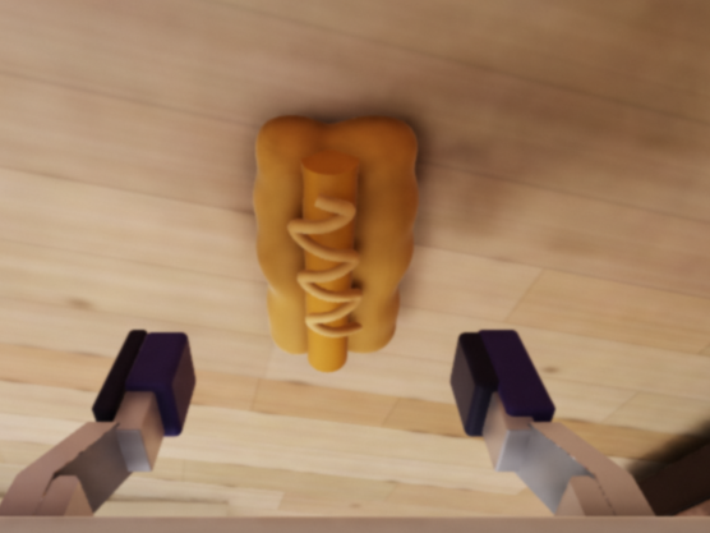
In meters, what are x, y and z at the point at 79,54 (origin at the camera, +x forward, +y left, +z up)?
(0.132, 0.075, 0.058)

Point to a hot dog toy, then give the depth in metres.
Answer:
(307, 254), 0.155 metres

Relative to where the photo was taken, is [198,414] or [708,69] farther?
[198,414]

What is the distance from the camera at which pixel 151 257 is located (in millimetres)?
184

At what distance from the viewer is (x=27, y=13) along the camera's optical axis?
124 millimetres

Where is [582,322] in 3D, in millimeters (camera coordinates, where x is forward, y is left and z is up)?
(221, -96, -24)

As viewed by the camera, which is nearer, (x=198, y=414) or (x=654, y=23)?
(x=654, y=23)

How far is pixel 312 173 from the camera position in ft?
0.437

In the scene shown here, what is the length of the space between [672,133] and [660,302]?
82 millimetres

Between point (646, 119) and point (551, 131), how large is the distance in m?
0.027

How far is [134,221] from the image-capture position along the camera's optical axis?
0.172m

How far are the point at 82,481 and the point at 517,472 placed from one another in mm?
105

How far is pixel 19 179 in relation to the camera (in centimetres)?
15.7

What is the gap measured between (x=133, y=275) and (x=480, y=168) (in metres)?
0.134

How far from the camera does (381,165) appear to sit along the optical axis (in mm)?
139

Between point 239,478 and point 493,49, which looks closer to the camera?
point 493,49

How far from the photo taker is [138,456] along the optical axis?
4.71 inches

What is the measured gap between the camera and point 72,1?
0.123 metres
